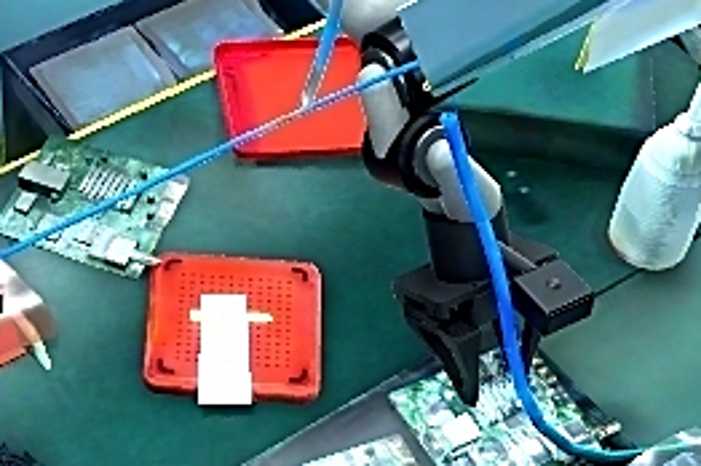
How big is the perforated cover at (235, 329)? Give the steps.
Physical size ≈ 12.8 cm
Opposite edges: (147, 323), (320, 336)
Apparent size = √((320 - 147)² + (336 - 323)²) = 173 px
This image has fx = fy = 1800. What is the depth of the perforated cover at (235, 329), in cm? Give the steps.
Depth = focal length · physical size / apparent size = 1800 · 12.8 / 173 = 133.2 cm
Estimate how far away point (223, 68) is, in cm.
149.8
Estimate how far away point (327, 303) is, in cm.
135.8
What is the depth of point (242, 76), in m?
1.49
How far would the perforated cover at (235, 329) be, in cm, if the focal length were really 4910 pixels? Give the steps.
Depth = focal length · physical size / apparent size = 4910 · 12.8 / 173 = 363.3 cm
